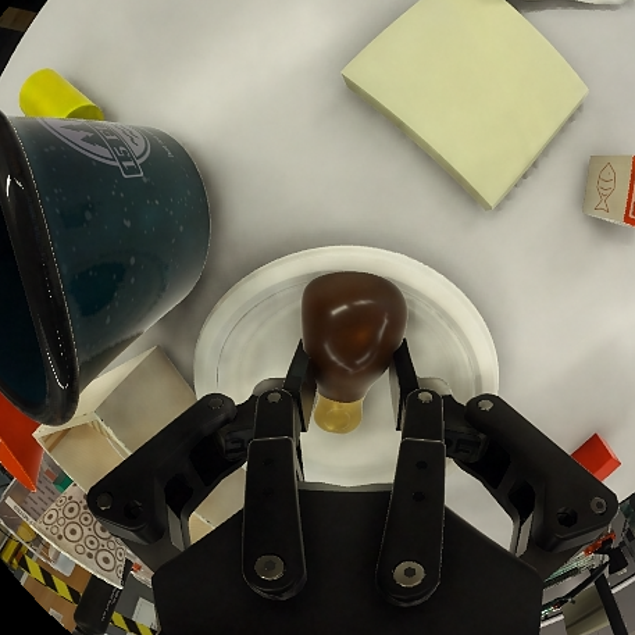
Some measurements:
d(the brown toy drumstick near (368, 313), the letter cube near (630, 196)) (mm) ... 119
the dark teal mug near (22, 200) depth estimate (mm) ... 40
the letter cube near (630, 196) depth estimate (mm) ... 70
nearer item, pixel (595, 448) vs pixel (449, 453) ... pixel (449, 453)
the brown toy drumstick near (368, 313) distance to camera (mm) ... 109
